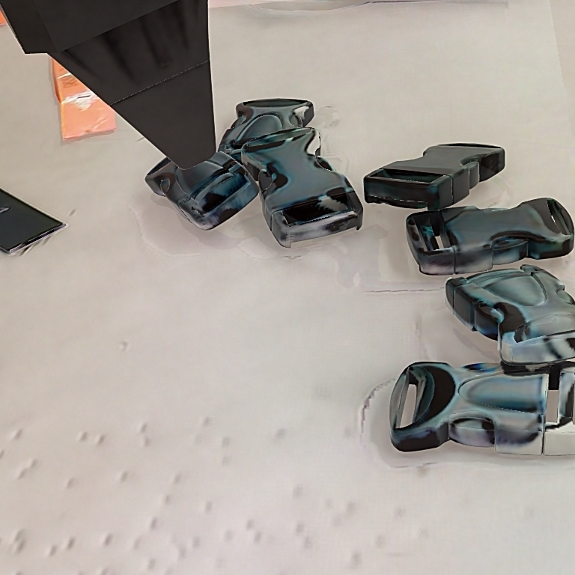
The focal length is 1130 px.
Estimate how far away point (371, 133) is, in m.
0.394
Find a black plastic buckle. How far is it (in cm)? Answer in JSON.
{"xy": [215, 195], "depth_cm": 34.0}
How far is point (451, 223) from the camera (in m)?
0.329
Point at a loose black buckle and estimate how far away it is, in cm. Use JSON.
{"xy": [481, 245], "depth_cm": 31.9}
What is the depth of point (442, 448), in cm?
26.8
